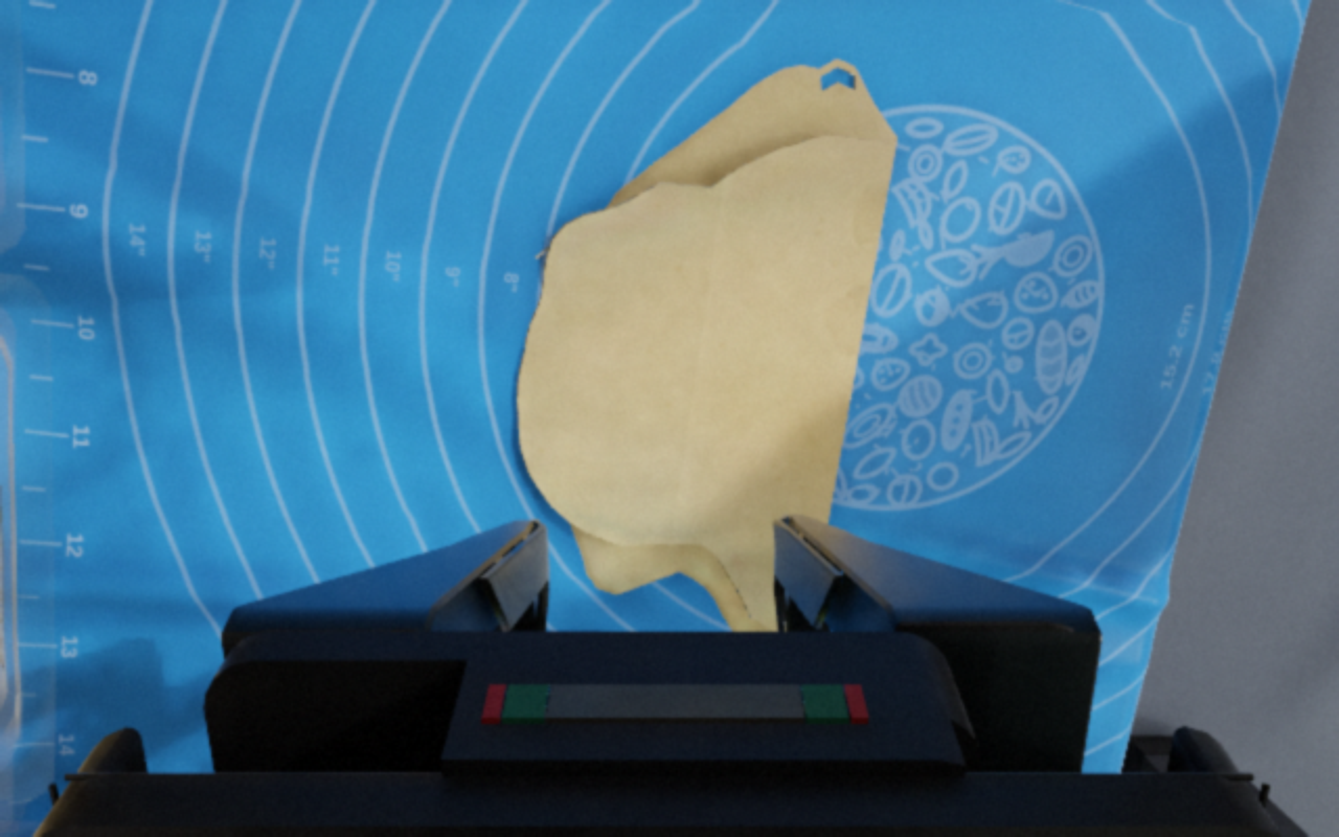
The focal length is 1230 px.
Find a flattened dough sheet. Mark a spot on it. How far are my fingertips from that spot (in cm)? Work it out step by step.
Where the fingertips would meet: at (664, 564), depth ≈ 20.0 cm
Flattened dough sheet: at (745, 319), depth ≈ 28.2 cm
Forward = object depth - fingertip depth = 28.2 - 20.0 = 8.2 cm
Right of the fingertips ≈ 1.8 cm
Down from the fingertips ≈ -4.6 cm
Total distance = √(forward² + right² + down²) = √(8.2² + 1.8² + (-4.6)²) = 9.6 cm
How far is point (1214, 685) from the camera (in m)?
0.62
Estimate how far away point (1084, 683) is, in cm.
12.2
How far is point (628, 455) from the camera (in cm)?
28.6
